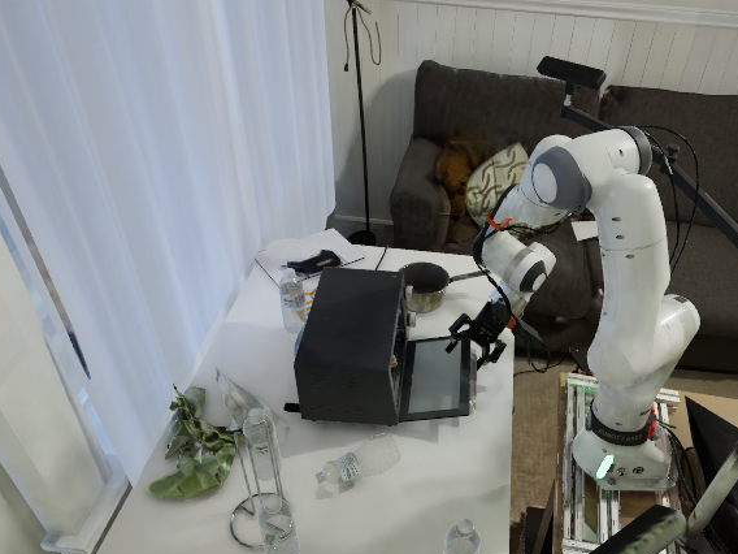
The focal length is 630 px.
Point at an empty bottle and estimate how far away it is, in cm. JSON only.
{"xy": [376, 462], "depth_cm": 133.2}
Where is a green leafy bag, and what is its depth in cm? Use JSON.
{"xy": [200, 474], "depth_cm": 131.6}
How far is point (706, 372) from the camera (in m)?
2.72
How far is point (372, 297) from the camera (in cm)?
150.8
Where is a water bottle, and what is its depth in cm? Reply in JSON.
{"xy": [278, 548], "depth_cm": 114.3}
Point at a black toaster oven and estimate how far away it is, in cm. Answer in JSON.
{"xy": [359, 324], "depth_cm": 143.3}
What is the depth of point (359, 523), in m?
1.29
